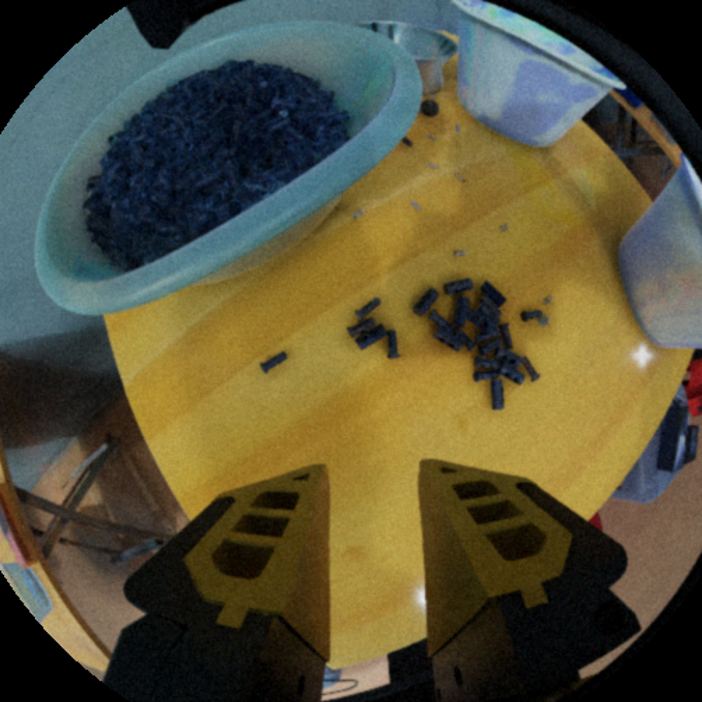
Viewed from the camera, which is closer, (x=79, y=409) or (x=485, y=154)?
(x=485, y=154)

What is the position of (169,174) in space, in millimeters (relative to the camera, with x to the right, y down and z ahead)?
(-138, -135, 157)

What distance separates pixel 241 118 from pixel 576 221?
0.294 m

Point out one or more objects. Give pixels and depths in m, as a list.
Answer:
- pale teal basin (354, 59): 0.134 m

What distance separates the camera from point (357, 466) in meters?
0.160

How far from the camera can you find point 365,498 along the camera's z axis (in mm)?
156

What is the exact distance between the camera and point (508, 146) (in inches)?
7.53

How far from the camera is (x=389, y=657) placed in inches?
7.13

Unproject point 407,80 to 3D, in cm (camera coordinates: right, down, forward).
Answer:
(3.0, -14.3, 10.1)

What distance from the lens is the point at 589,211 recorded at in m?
0.179

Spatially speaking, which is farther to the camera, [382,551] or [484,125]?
[484,125]

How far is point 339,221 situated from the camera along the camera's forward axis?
18.3 cm

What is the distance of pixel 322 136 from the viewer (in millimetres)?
167

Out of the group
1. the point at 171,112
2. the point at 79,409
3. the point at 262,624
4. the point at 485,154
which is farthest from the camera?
the point at 79,409

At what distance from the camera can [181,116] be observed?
0.468 ft

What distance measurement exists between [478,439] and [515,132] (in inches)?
10.67

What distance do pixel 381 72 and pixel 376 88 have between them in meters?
0.013

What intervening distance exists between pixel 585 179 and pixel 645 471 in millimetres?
561
